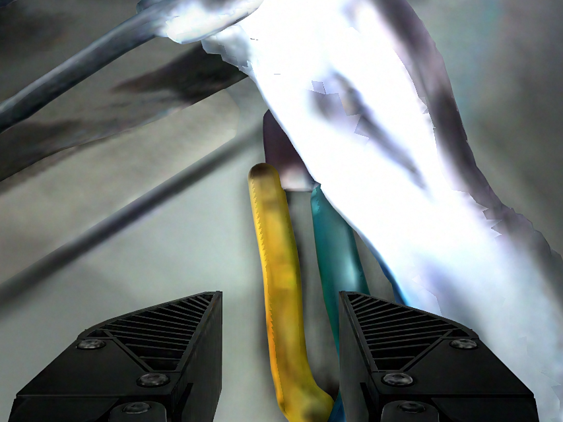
Along the optical axis, point column 457, row 340 is offset behind point column 523, row 386 by 22 millimeters.
Measured from the camera, point column 352, row 95 is 153 millimeters away.
Along the camera's viewing axis, point column 421, row 357 is 115 millimeters out.
Checking point column 90, row 403 against point column 56, row 40, the farther from the camera turns out to be point column 56, row 40.
